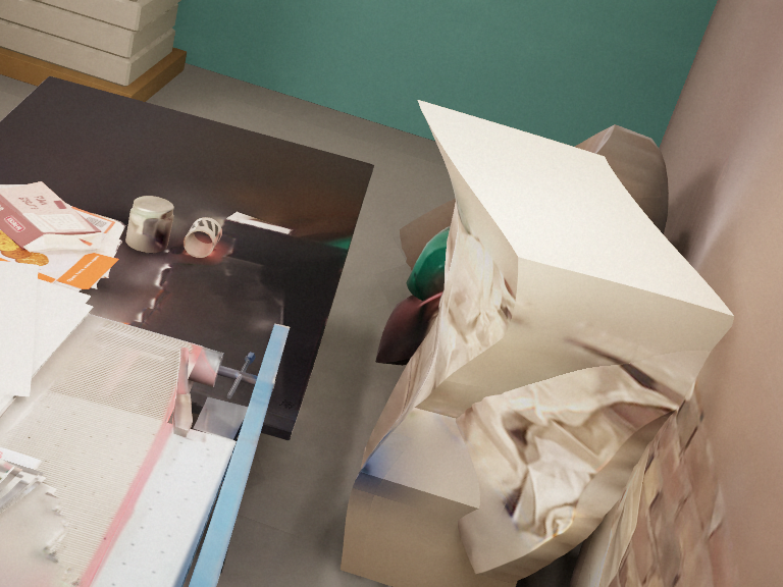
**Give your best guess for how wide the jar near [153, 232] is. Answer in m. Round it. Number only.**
0.1

